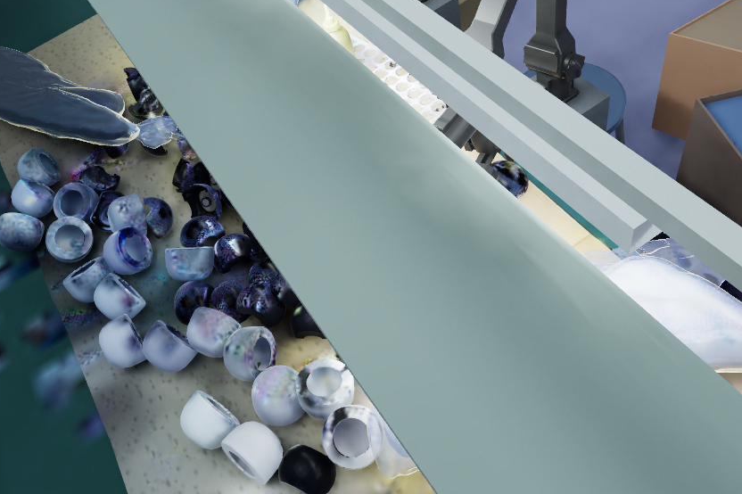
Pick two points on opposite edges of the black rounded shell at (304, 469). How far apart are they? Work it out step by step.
True size ~ 8.1 cm
Edge pixels: (282, 459), (334, 482)
Size in pixels = sqrt((334 - 282)**2 + (482 - 459)**2) = 57 px
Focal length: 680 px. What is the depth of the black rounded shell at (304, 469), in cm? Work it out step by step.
Depth = focal length * true size / size in pixels = 680 * 8.1 / 57 = 96.6 cm
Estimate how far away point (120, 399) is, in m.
1.14
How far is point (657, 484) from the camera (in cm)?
47.1
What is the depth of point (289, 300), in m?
1.12
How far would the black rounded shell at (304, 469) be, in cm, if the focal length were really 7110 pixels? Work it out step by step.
Depth = focal length * true size / size in pixels = 7110 * 8.1 / 57 = 1010.4 cm
